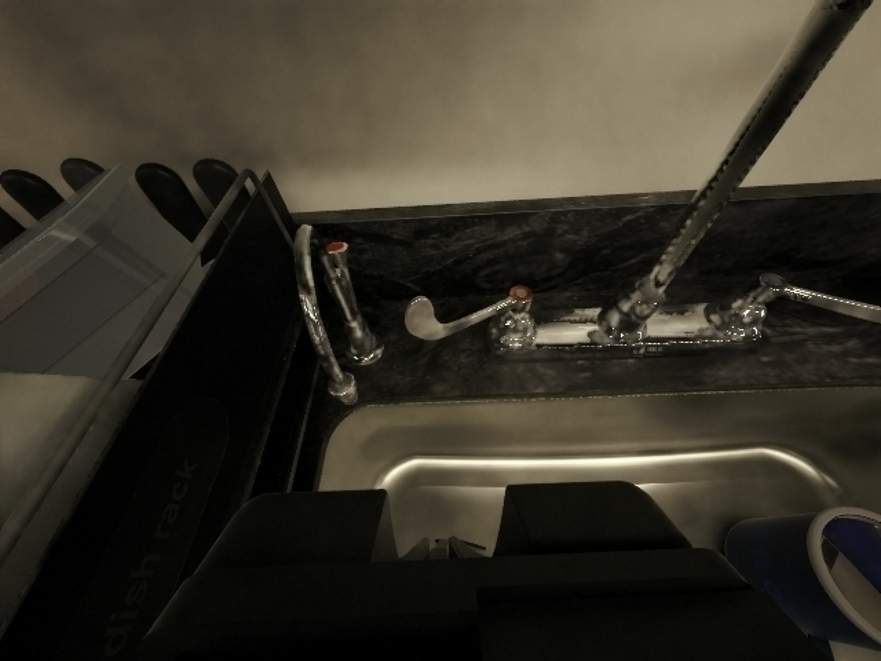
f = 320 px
**Question:** Given the gripper's current pointing direction, how far ahead of the fingertips is the faucet handle near (767, 289)? Answer in inches.
**Answer:** 5.5 inches.

**Question:** If the end effector should aim straight at the faucet spout near (829, 29), what in-plane move is needed? Answer in inches.
**Answer:** 6.2 inches to the right, then 8.1 inches up.

**Question:** What's the approach distance from the fingertips to the faucet spout near (829, 29)? Answer in inches.
**Answer:** 1.8 inches.

